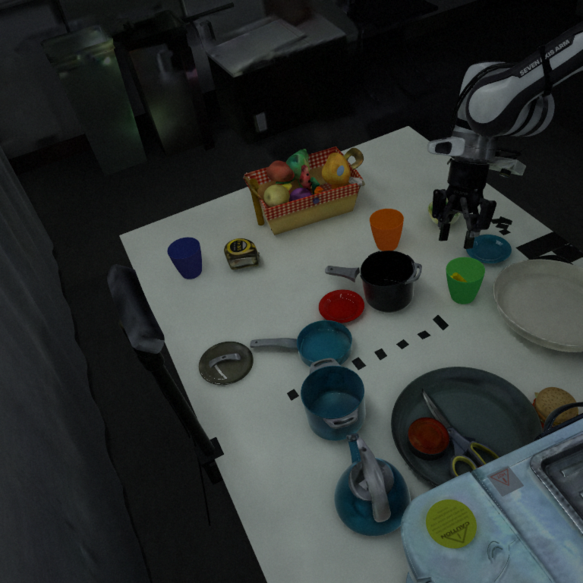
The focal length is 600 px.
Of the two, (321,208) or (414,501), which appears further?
(321,208)

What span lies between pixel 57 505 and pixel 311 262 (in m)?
0.74

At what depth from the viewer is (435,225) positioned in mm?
1460

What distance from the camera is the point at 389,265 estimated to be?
1316 mm

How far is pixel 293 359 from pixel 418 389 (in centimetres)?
26.2

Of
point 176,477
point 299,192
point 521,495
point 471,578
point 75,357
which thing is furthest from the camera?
point 75,357

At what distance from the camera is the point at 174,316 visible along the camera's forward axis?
135.4 cm

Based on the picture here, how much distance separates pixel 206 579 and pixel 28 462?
86.7 cm

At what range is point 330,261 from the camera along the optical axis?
4.647ft

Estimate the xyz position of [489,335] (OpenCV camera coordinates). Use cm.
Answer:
(39.7, 8.9, 119.8)

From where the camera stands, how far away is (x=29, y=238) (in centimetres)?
218.5

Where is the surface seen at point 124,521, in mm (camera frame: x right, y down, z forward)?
(-456, 631, 1634)

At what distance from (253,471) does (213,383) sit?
8.46 inches

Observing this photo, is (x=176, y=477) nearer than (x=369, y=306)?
No

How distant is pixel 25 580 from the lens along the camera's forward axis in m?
0.81

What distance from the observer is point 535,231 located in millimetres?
1396

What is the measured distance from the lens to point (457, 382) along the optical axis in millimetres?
1117
